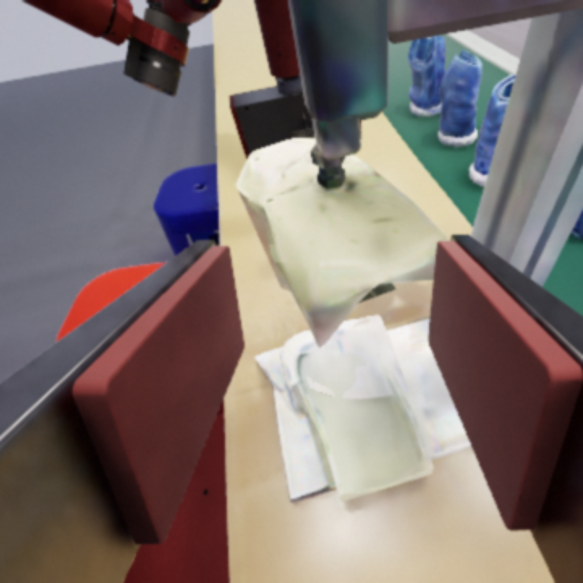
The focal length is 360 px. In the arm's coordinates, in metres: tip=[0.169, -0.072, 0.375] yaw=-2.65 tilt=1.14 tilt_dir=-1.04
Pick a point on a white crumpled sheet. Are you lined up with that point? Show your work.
White crumpled sheet: at (363, 337)
Going straight down, the gripper lands at: (375, 526)
Gap right in the picture: about 0.002 m
Gap up in the picture: about 0.150 m
Picture right, in the arm's axes = (cos(yaw), sin(yaw)) = (cos(-2.65), sin(-2.65)) = (-0.882, -0.472)
Picture up, in the arm's axes = (-sin(yaw), cos(yaw)) = (0.472, -0.882)
Move = gap right * picture right + gap up * picture up = 0.002 * (-0.882, -0.472) + 0.150 * (0.472, -0.882) = (0.069, -0.133) m
Target = tip + move = (0.169, -0.072) + (0.069, -0.133) = (0.238, -0.205) m
Length of the move = sqrt(0.069^2 + (-0.133)^2) = 0.150 m
Lined up (within 0.02 m)? 0.150 >= 0.02, so no
